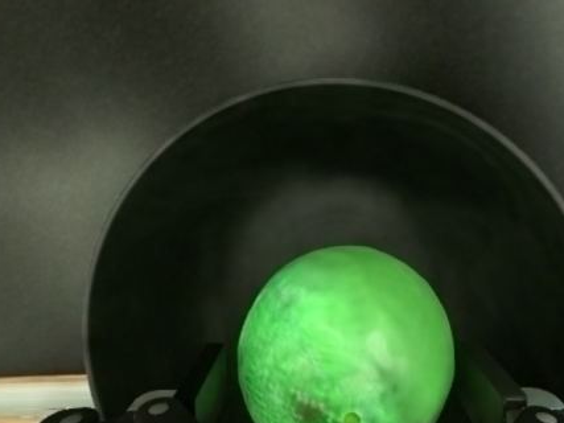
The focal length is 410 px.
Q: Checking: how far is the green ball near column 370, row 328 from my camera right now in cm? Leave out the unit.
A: 11.9
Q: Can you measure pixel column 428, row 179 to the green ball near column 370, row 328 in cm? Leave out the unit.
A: 7.5
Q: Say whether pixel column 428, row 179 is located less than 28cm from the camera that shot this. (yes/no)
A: Yes.
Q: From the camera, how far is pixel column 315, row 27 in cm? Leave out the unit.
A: 19.0
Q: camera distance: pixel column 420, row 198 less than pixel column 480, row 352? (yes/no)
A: No.
